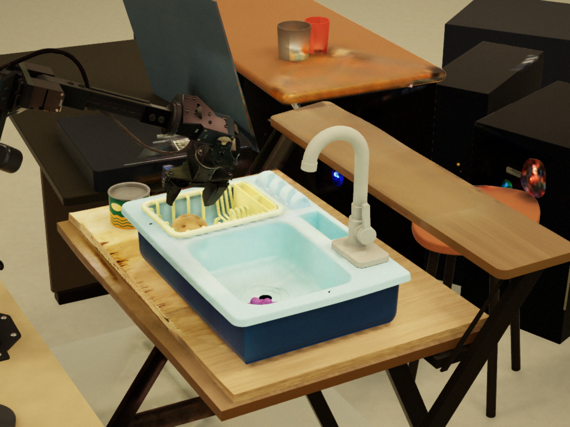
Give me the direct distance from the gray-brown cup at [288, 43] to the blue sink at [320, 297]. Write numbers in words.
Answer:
four feet
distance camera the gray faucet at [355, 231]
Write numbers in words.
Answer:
five feet
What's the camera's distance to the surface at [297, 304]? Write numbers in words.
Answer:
five feet
